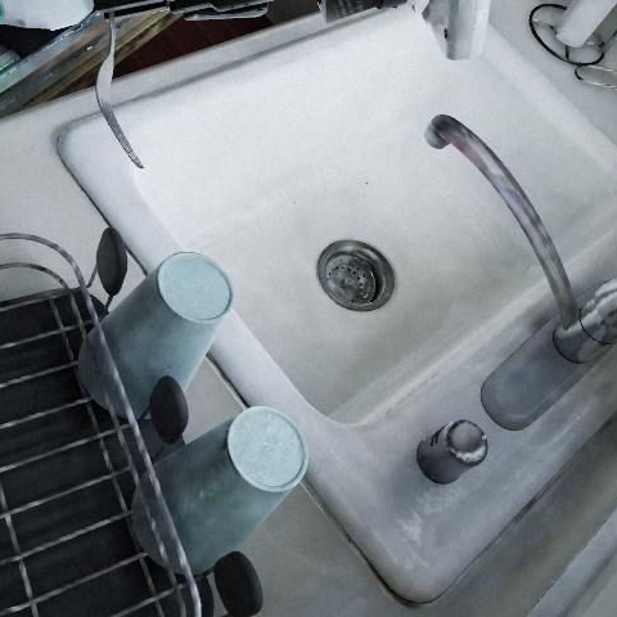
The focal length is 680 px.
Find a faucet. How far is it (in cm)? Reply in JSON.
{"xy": [548, 377], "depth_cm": 67.4}
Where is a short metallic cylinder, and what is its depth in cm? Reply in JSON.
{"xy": [432, 458], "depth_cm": 58.8}
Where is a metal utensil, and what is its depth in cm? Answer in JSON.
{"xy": [103, 98], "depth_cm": 39.8}
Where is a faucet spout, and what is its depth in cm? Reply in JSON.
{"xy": [435, 134], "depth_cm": 60.6}
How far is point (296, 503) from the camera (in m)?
0.570
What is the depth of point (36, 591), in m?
0.469
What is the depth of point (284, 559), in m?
0.546
